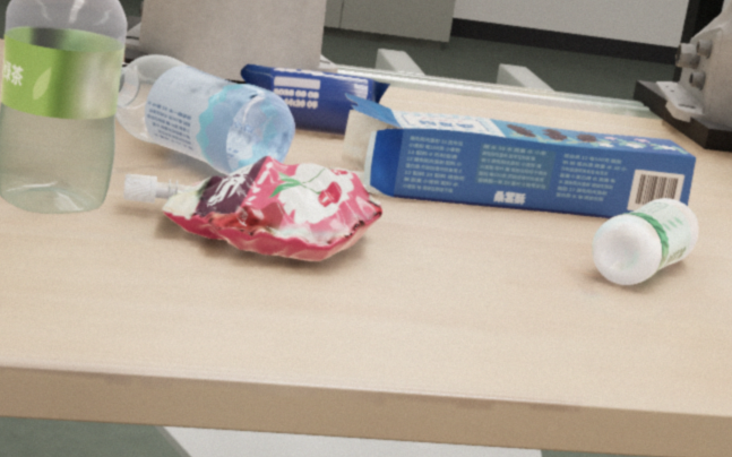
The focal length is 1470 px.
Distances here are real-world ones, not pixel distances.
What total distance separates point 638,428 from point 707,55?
0.715 meters

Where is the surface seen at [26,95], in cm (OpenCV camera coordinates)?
(-18.3, -7.2, 80.4)

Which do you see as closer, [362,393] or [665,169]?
[362,393]

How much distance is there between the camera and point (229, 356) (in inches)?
26.32

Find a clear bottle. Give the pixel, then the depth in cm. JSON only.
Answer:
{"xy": [42, 170], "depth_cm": 81.2}

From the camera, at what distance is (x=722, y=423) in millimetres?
687

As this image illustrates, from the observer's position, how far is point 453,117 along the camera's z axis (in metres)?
1.005

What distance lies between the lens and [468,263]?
856mm

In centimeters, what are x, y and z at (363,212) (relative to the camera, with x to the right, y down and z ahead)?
(-0.1, -0.9, 82.6)

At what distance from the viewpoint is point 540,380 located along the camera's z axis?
2.278ft

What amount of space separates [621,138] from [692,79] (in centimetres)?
34.4

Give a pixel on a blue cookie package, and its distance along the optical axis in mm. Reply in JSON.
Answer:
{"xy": [449, 147], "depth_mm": 964}

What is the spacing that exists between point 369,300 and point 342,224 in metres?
0.059

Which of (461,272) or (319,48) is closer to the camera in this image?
(461,272)

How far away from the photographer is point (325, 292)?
0.771 metres

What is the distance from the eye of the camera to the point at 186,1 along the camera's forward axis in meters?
1.184

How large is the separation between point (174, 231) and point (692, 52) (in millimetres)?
691

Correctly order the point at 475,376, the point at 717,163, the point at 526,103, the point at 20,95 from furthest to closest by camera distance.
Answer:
the point at 526,103 → the point at 717,163 → the point at 20,95 → the point at 475,376

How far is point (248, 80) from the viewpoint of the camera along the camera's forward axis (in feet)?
3.658
